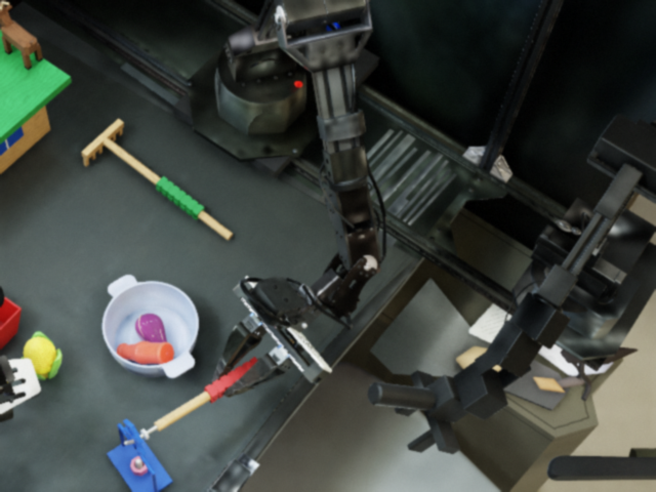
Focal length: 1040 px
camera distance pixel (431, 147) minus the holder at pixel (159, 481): 0.30 m.
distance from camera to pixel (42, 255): 1.40 m.
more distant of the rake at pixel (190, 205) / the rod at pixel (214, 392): The rake.
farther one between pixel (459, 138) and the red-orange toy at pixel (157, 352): Pixel (459, 138).
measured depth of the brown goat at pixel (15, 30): 1.34 m.
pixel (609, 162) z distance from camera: 1.12 m.
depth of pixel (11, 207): 1.43 m.
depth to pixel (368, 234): 1.21 m.
